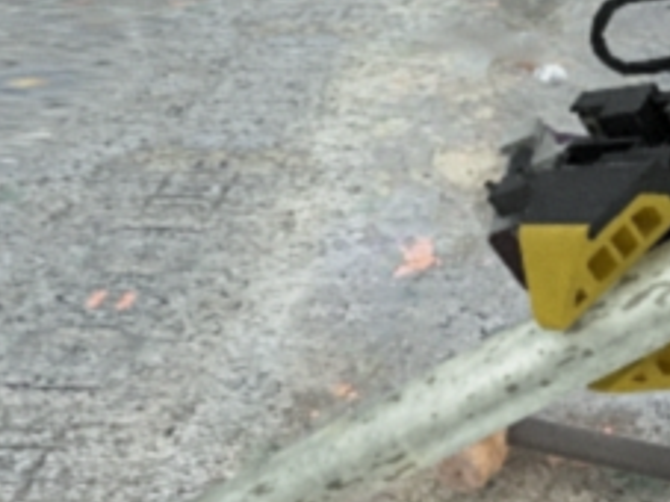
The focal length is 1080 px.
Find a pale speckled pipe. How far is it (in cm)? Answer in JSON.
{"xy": [520, 373], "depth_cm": 40.6}
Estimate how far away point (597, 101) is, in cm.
43.1
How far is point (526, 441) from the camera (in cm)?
68.9
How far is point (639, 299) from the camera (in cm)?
39.4
